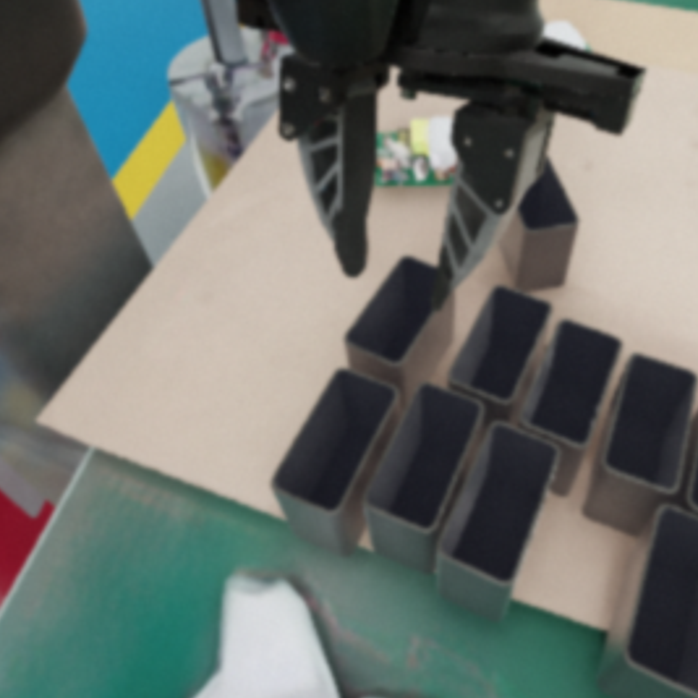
Depth check: is the cardboard sheet at (678, 45) in front of the point at (254, 369) from the camera's point of view?
Answer:
Nope
Depth check: is the point at (233, 639) in front of the point at (673, 322) from the camera's point of view?
Answer:
Yep
Depth check: is the point at (471, 304) in front of the point at (315, 469) from the camera's point of view?
Answer:
Nope
Depth check: is the point at (393, 74) in front of the point at (636, 328) from the camera's point of view?
Answer:
Nope
